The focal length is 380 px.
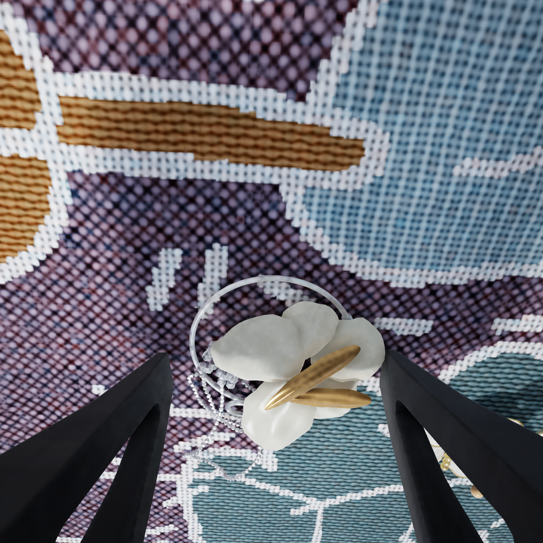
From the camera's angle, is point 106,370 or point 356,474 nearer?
point 106,370

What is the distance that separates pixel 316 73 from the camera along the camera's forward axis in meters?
0.084

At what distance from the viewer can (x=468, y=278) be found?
111 millimetres

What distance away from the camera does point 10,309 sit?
114 millimetres

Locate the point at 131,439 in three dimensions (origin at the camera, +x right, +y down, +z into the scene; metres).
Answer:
(-0.037, 0.045, 0.101)

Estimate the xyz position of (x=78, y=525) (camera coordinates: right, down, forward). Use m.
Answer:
(-0.085, 0.112, 0.169)

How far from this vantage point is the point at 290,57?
0.083 metres

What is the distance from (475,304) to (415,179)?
0.046 metres

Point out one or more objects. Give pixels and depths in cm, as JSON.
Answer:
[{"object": "beaded strands", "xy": [223, 374], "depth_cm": 12.1}, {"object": "large thin hoop", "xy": [222, 291], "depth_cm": 10.9}, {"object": "white artificial flower", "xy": [355, 355], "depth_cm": 10.5}]

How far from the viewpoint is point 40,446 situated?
0.065 meters

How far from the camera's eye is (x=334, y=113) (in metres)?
0.088

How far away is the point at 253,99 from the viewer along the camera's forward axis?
0.286 feet

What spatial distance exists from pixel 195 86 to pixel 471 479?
0.319ft

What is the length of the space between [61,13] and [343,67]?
6.0cm

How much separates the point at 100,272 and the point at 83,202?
0.83 inches

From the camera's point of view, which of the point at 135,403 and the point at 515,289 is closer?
the point at 135,403

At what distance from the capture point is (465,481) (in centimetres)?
15.7

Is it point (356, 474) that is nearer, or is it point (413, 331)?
point (413, 331)
